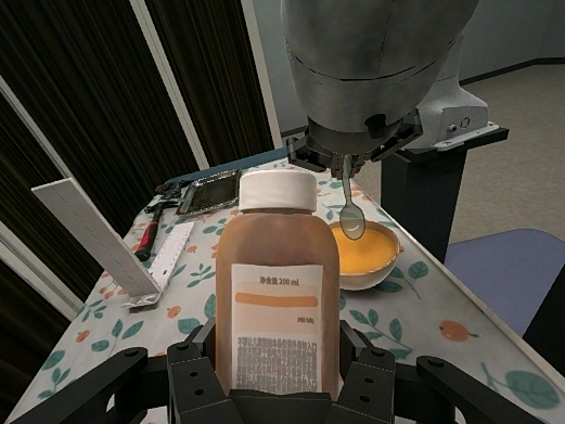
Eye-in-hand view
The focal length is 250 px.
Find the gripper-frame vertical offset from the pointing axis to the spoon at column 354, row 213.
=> Up by 0.086 m.
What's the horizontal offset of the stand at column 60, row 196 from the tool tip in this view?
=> Left by 0.273 m.
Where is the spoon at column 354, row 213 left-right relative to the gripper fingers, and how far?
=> Right by 0.104 m.
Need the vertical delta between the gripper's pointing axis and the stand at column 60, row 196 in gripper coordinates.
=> Up by 0.105 m.
